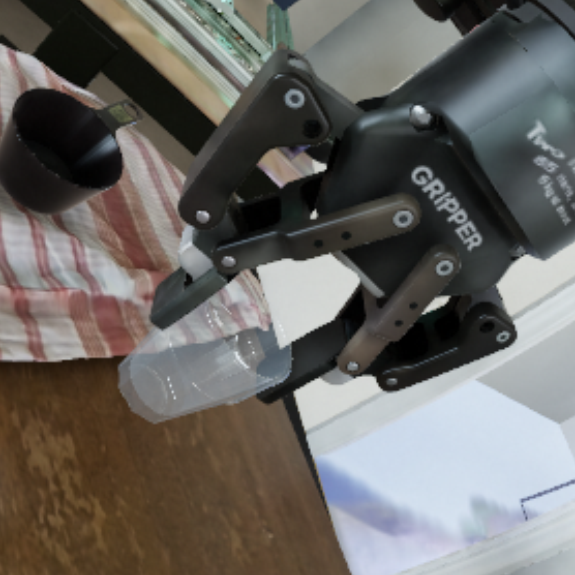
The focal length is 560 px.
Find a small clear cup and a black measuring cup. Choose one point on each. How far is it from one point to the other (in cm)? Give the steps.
Small clear cup: at (243, 338), depth ≈ 24.6 cm
Black measuring cup: at (36, 147), depth ≈ 35.3 cm
Difference in the image plane ≈ 17.9 cm
Depth difference = 35.3 - 24.6 = 10.7 cm
Straight-line distance = √(difference in the image plane² + depth difference²) = √(17.9² + 10.7²) = 20.9 cm
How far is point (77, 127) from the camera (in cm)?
36.4
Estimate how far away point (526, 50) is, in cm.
13.2
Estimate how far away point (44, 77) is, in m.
0.42
